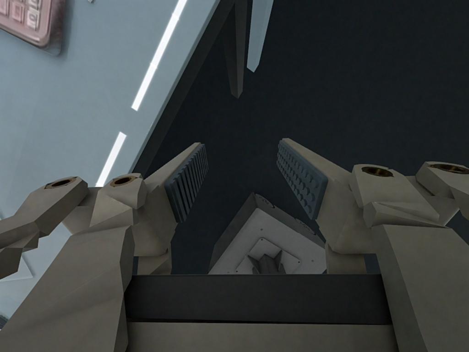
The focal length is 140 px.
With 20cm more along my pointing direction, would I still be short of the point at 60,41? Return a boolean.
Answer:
False
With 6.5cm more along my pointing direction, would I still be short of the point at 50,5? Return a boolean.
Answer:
True
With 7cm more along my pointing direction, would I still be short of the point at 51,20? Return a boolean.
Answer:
True
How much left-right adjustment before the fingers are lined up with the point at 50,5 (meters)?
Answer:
Left by 0.197m
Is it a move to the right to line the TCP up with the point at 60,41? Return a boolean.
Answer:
False
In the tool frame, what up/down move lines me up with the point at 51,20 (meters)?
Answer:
Up by 0.109m
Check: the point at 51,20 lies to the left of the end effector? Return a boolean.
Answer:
True
